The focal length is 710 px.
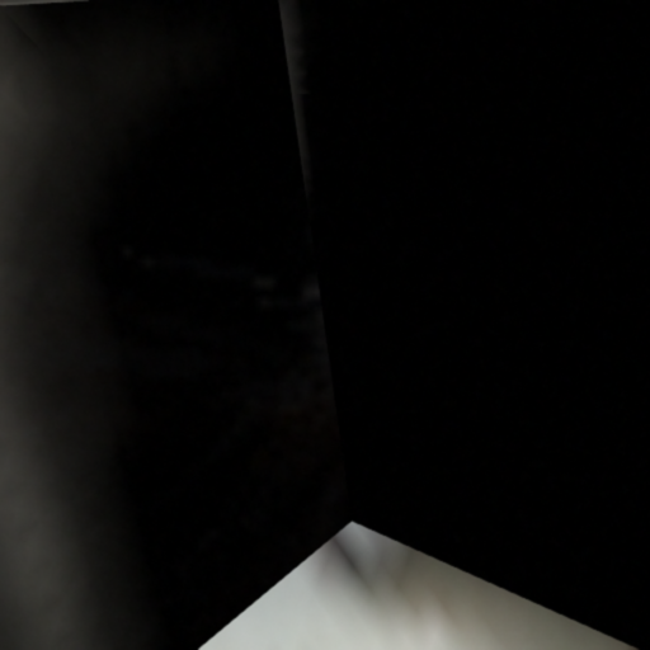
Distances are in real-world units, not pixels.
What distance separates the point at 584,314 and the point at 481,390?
0.575 meters

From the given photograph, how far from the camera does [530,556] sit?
2.974 metres

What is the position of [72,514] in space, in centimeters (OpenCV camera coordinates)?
(-89.0, 67.0, 250.1)

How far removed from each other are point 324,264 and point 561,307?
1.117m

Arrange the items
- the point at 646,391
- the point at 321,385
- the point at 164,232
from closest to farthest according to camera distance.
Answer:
the point at 646,391, the point at 164,232, the point at 321,385

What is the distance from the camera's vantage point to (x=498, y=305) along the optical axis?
2634 mm

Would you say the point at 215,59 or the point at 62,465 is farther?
the point at 215,59

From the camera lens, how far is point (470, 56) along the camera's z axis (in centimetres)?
235.8

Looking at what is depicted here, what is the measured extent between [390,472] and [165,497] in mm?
1112

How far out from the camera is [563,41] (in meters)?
2.139

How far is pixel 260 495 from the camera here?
3.193m

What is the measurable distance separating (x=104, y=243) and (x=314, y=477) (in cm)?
161.0

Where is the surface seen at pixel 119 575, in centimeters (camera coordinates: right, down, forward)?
(-77.9, 95.2, 269.1)

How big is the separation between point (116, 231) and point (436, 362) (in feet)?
4.487

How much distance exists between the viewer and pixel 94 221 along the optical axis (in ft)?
7.829

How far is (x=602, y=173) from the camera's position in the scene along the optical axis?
86.65 inches

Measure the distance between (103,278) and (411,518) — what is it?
6.132ft

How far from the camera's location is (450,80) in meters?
2.439

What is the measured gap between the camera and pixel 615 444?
2512 mm

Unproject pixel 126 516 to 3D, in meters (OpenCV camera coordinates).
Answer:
(-0.749, 0.720, 2.670)

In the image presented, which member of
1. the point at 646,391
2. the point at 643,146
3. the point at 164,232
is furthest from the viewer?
the point at 164,232

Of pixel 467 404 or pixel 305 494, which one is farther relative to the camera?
pixel 305 494

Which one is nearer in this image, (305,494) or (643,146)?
(643,146)
